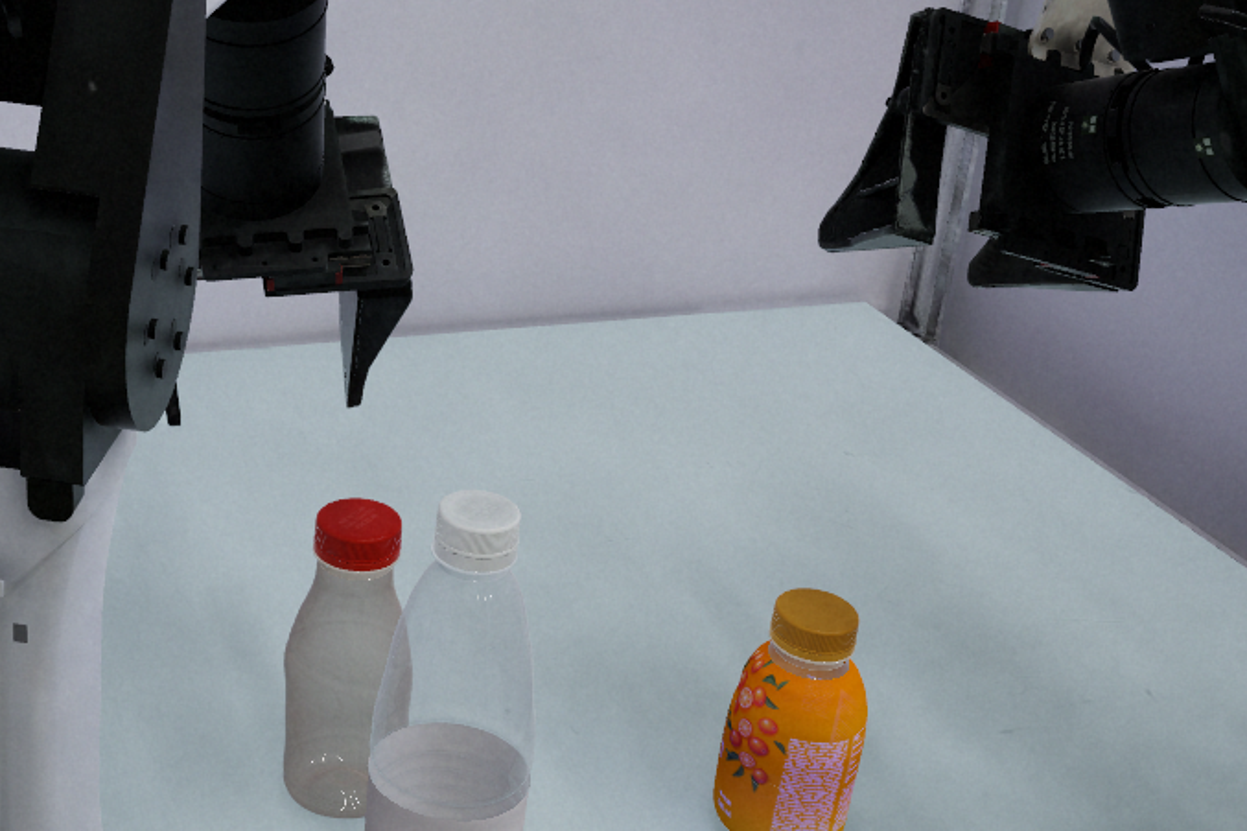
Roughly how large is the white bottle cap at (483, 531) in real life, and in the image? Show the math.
Physical span ≈ 3.2 cm
Endpoints: (434, 525), (519, 536)
Span in the image = √((519 − 434)² + (536 − 525)²) = 86 px
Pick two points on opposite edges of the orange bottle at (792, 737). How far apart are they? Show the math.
Physical span ≈ 6.3 cm
Endpoints: (725, 723), (861, 753)
Span in the image = √((861 − 725)² + (753 − 723)²) = 139 px
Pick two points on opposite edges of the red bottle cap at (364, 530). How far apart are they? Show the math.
Physical span ≈ 3.9 cm
Endpoints: (314, 530), (401, 530)
Span in the image = 401 − 314 = 87 px
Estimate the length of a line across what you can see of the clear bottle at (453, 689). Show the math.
Physical span ≈ 5.9 cm
Endpoints: (381, 685), (534, 695)
Span in the image = √((534 − 381)² + (695 − 685)²) = 153 px
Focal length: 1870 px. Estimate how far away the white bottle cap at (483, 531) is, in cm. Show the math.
Distance = focal length × physical span / span in the image = 1870 × 3.2 / 86 = 69.6 cm
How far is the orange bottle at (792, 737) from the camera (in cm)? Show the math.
Distance = focal length × physical span / span in the image = 1870 × 6.3 / 139 = 84.8 cm
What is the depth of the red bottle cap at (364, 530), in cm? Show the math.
Distance = focal length × physical span / span in the image = 1870 × 3.9 / 87 = 83.8 cm
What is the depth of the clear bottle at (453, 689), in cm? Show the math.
Distance = focal length × physical span / span in the image = 1870 × 5.9 / 153 = 72.1 cm
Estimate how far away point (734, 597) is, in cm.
110.4
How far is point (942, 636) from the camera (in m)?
1.084
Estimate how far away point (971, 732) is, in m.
0.997
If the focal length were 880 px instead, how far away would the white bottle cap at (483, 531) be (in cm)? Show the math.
Distance = focal length × physical span / span in the image = 880 × 3.2 / 86 = 32.7 cm
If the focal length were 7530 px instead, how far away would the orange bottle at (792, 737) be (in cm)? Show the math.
Distance = focal length × physical span / span in the image = 7530 × 6.3 / 139 = 341.3 cm
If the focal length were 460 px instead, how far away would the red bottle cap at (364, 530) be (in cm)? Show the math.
Distance = focal length × physical span / span in the image = 460 × 3.9 / 87 = 20.6 cm
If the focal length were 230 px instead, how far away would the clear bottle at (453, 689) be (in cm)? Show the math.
Distance = focal length × physical span / span in the image = 230 × 5.9 / 153 = 8.9 cm
